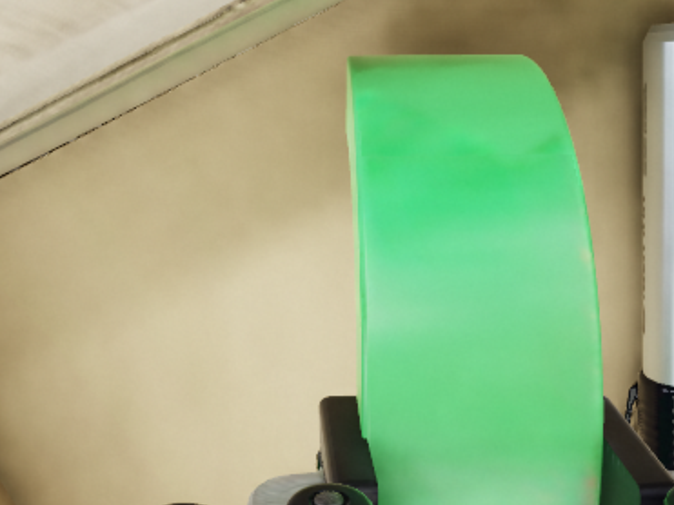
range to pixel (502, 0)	0.220 m
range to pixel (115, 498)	0.249 m
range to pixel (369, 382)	0.145 m
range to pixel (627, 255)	0.237 m
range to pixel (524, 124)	0.165 m
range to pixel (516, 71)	0.182 m
